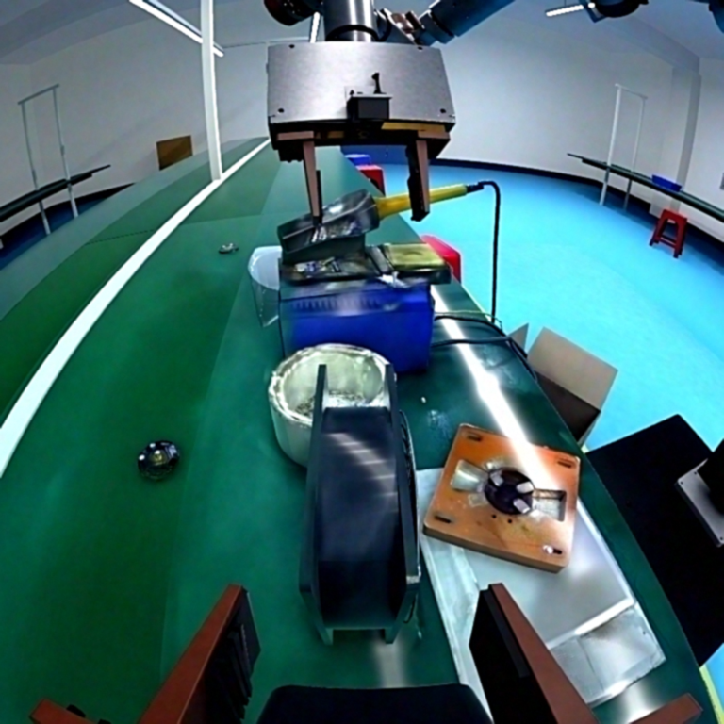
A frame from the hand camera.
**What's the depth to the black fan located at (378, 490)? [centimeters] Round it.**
I'd say 14 centimeters.

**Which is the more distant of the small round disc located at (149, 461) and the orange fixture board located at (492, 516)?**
the small round disc

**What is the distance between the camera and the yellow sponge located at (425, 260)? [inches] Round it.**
14 inches from the camera.

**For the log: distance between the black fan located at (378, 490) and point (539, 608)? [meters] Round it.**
0.16 meters or so.

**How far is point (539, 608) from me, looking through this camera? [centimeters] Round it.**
It's about 19 centimeters away.

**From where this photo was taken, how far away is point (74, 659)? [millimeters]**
Depth: 140 millimeters.

